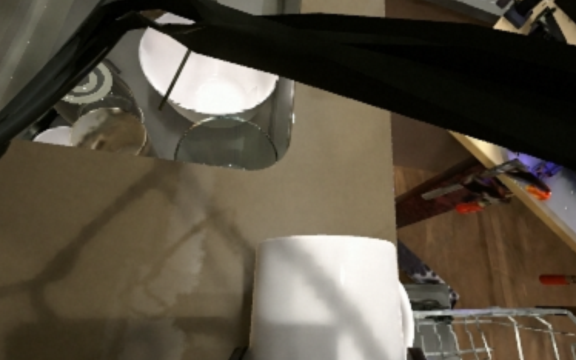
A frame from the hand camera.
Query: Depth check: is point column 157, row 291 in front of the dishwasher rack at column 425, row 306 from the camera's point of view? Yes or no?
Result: yes
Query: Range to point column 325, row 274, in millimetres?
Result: 121
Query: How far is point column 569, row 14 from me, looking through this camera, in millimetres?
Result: 645
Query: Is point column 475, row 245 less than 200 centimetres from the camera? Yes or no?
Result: yes
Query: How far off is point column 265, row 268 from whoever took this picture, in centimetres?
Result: 13.8
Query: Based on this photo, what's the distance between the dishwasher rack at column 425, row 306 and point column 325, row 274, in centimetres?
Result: 35.8
